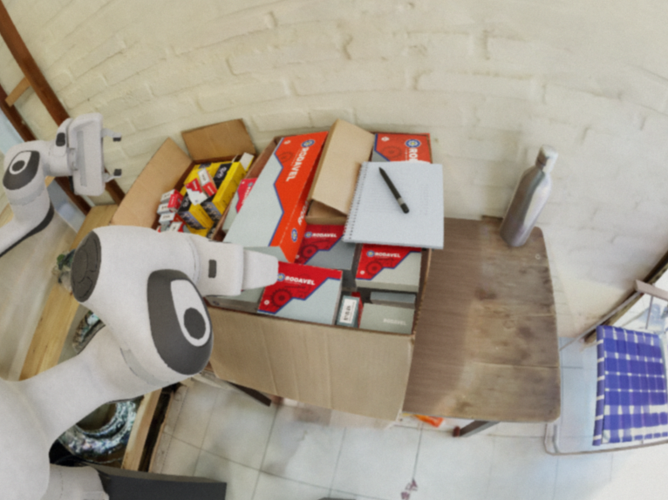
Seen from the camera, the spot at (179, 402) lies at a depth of 142.4 centimeters.
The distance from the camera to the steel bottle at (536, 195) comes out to 63.7 centimeters.
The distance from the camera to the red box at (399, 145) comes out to 67.1 centimeters.
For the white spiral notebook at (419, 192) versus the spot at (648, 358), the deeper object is the spot at (648, 358).
